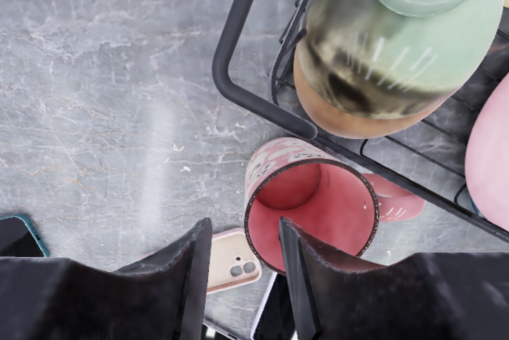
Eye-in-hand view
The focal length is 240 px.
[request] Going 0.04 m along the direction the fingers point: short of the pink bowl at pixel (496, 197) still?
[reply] Yes.
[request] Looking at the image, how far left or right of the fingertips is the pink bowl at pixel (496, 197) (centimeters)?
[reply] Roughly 23.4 cm right for the pink bowl at pixel (496, 197).
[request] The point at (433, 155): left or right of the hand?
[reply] Right, as far as I can tell.
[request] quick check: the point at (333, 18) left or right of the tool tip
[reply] Right, I think.
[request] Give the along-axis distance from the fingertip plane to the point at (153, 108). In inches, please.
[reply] That'd be 5.7 in.
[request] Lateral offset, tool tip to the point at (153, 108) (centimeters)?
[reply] Probably 9.3 cm left.
